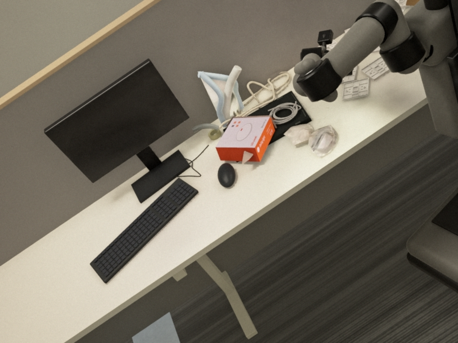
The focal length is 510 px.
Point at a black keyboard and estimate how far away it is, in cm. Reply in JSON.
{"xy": [129, 240], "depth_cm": 176.4}
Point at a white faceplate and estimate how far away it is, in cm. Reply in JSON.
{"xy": [351, 87], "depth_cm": 179.4}
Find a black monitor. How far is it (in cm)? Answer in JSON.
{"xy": [101, 145], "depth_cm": 184.1}
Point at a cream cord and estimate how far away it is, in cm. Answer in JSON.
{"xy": [260, 104], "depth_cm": 193.7}
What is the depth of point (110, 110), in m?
1.785
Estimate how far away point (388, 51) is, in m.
1.253
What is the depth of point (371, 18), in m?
1.194
